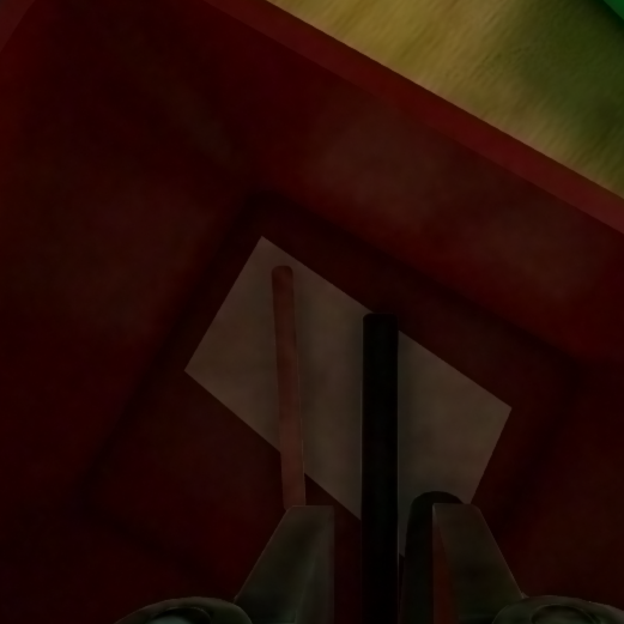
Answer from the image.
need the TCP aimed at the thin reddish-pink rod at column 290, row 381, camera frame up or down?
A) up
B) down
A) up

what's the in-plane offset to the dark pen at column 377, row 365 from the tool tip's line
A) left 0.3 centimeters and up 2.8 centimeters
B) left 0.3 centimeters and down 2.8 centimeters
A) left 0.3 centimeters and up 2.8 centimeters

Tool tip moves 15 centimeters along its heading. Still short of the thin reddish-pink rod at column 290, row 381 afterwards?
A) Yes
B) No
B) No

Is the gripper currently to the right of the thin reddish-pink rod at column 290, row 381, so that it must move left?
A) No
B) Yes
B) Yes

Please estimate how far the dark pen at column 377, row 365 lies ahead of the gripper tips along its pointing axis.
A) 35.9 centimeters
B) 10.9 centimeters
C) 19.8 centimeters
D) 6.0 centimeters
D) 6.0 centimeters

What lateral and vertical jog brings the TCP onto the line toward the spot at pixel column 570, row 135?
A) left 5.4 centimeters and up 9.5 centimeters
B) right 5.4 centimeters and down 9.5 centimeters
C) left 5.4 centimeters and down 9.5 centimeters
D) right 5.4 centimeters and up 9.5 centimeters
D) right 5.4 centimeters and up 9.5 centimeters

